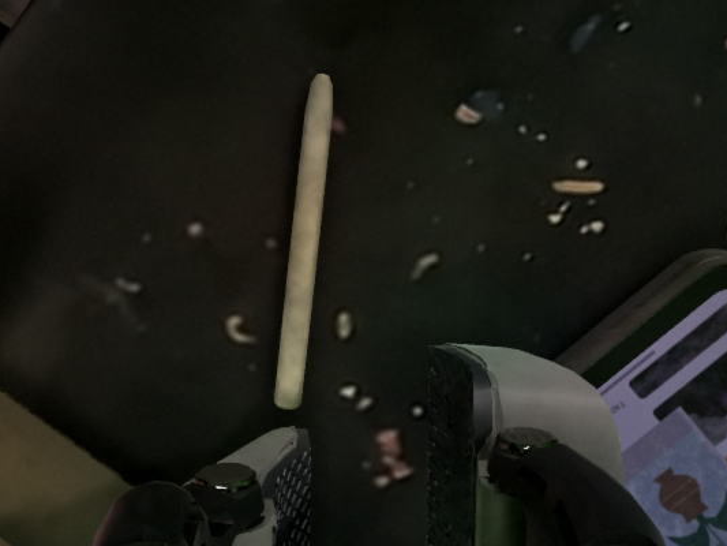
Operator: Quick one: depth of the point at <674, 111>, in cm?
Robot: 17.4 centimeters
Operator: camera to the point at <351, 144> distance pls
[cm]
Robot: 17.4 centimeters
Operator: How far back from the lens is the thin off-white stick at <303, 236>, in cm?
Robot: 17.0 centimeters
Operator: From where this photo was taken, how far away is the point at <263, 36>, in cm?
Robot: 17.0 centimeters
Operator: Checking: how far is the point at <239, 294> from my camera right now, in cm?
Robot: 17.9 centimeters
